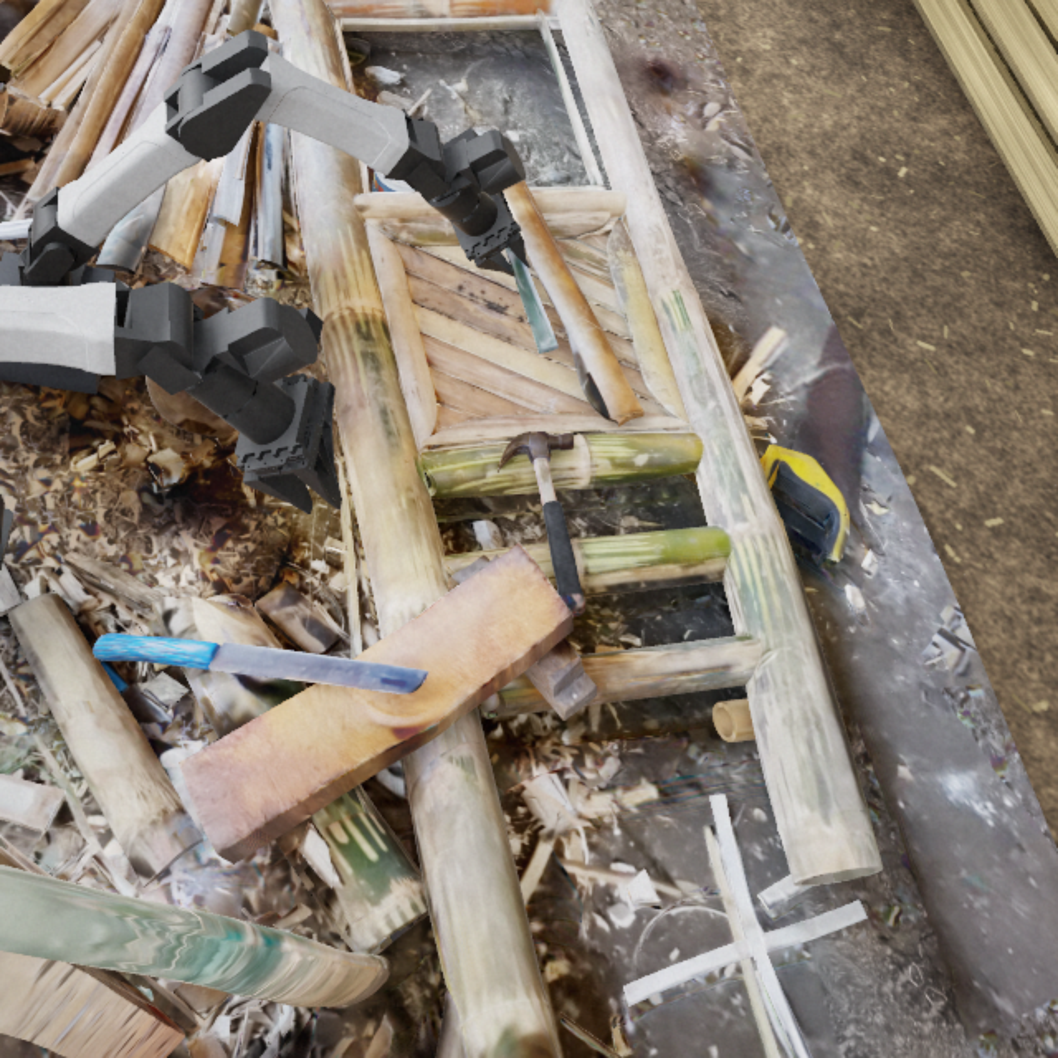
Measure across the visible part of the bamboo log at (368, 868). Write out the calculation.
True size ≈ 11.0 cm
Opposite edges: (317, 903), (403, 846)
Size in pixels = sqrt((403 - 317)^2 + (903 - 846)^2) = 103 px
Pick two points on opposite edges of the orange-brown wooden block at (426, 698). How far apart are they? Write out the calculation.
True size ≈ 44.6 cm
Opposite edges: (213, 846), (564, 603)
Size in pixels = sqrt((564 - 213)^2 + (846 - 603)^2) = 427 px
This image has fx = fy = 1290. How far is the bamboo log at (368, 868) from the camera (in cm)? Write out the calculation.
Distance = focal length * true size / size in pixels = 1290 * 11.0 / 103 = 137.8 cm
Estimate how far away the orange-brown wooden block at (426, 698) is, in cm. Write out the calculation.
Distance = focal length * true size / size in pixels = 1290 * 44.6 / 427 = 134.7 cm
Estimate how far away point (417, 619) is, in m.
1.424
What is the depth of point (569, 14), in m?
2.194
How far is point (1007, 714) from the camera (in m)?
1.788
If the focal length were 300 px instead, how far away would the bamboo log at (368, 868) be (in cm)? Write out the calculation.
Distance = focal length * true size / size in pixels = 300 * 11.0 / 103 = 32.0 cm
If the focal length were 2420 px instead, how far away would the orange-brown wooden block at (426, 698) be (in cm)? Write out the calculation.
Distance = focal length * true size / size in pixels = 2420 * 44.6 / 427 = 252.8 cm
